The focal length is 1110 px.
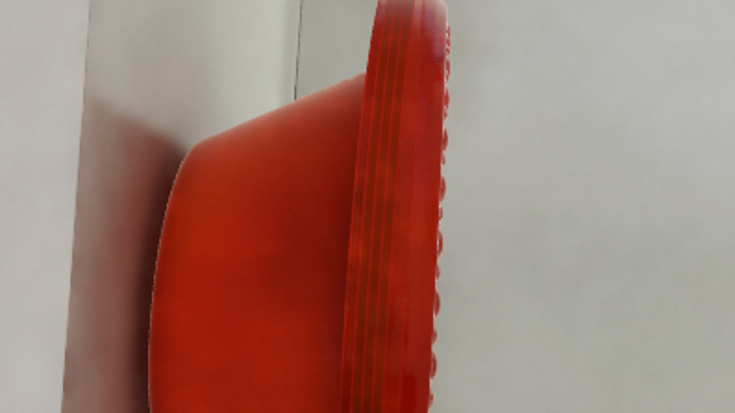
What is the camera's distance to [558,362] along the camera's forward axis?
18.13 inches

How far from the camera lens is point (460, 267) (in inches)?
18.26

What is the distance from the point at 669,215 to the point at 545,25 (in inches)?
3.72

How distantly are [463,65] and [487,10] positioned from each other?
25 mm

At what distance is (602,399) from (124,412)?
0.288 m

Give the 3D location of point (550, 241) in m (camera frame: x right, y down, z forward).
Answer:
(0.076, 0.015, 0.463)

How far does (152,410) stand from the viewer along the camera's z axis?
0.223 m

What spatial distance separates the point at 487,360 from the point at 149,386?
10.17 inches

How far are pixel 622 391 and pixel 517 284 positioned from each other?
0.062 metres

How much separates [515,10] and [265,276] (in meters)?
0.288

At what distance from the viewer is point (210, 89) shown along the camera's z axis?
0.923 feet

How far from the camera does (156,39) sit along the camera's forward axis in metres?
0.221

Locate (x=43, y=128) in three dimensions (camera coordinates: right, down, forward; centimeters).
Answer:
(-5.2, -1.2, 17.5)

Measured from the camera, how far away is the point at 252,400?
20.9cm

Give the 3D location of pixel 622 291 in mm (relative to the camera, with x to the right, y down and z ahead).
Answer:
(106, 35, 461)

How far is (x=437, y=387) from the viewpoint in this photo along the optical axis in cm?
46.2

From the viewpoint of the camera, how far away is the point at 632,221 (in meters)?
0.462

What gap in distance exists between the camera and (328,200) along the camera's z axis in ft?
0.684
